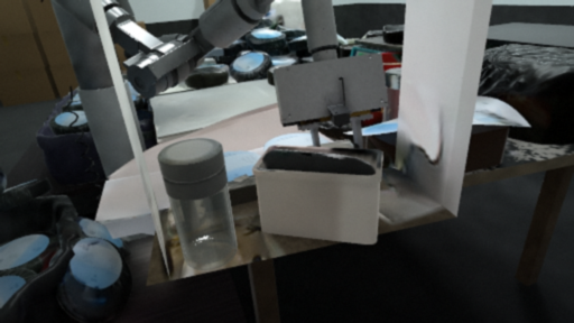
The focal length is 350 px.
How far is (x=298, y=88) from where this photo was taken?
0.519 metres

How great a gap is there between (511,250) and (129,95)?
170.5cm

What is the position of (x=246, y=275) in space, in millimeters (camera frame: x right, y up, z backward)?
(-180, -501, -1535)

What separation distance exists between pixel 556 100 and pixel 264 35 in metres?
1.251

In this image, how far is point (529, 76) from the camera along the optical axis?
35.03 inches

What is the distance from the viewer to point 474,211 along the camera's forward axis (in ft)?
6.021

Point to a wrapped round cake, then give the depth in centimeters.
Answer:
(88, 278), 90.4 centimeters

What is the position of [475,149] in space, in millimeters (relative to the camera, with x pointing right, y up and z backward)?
(387, 24, -714)

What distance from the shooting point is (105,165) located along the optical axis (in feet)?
4.044

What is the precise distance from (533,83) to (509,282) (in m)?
0.908

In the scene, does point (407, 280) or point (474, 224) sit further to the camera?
point (474, 224)

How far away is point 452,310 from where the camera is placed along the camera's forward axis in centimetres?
130.3

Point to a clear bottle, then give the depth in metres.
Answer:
[202, 232], 0.422 metres

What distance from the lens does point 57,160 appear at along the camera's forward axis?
5.117ft

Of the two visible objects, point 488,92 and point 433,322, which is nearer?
point 488,92

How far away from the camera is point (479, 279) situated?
4.668 ft

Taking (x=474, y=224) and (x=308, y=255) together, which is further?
(x=474, y=224)

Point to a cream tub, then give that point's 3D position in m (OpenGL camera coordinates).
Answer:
(284,195), at (-0.004, -0.046, -0.472)

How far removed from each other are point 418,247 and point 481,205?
529mm

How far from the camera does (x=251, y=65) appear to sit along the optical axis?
1.628 metres
